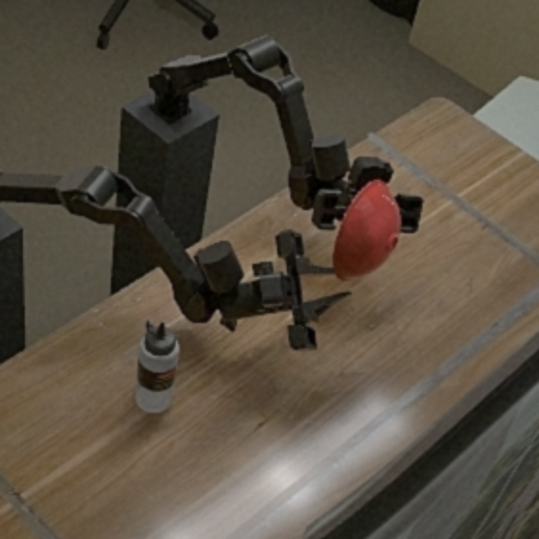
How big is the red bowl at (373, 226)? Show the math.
Physical size ≈ 15.5 cm
Opposite edges: (354, 278), (386, 183)
Size in pixels = √((386 - 354)² + (278 - 183)²) = 100 px
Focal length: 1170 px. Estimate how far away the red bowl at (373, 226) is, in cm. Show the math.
Depth = focal length × physical size / size in pixels = 1170 × 15.5 / 100 = 181.3 cm
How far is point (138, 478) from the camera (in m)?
1.79
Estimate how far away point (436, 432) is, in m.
0.77
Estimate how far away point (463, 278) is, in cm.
209.5
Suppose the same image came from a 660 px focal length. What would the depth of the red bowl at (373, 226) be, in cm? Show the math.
Depth = focal length × physical size / size in pixels = 660 × 15.5 / 100 = 102.3 cm
